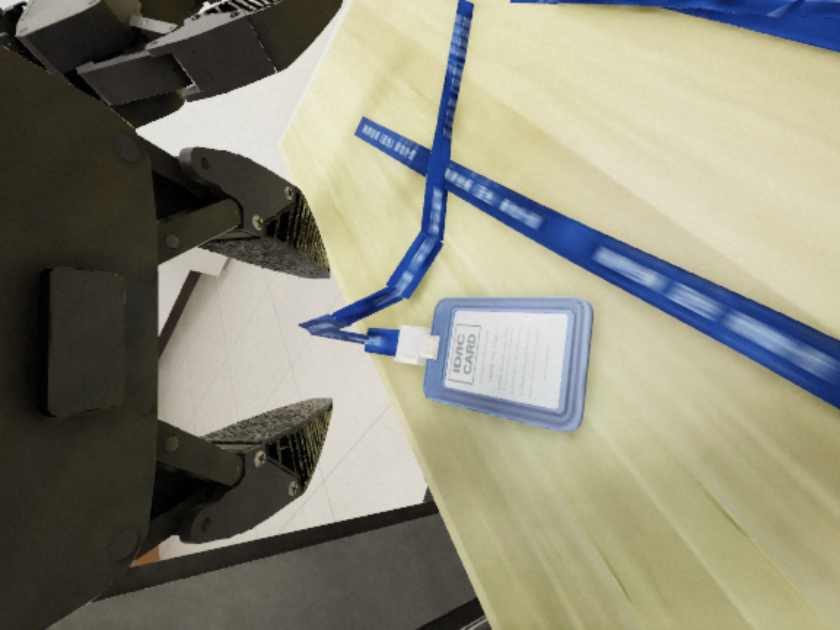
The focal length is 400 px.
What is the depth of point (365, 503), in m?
1.40
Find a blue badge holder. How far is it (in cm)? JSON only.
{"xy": [535, 356], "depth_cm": 21.5}
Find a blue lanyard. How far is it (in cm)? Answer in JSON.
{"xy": [718, 308], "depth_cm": 16.4}
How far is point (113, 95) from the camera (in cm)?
20.9
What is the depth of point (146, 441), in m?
0.07
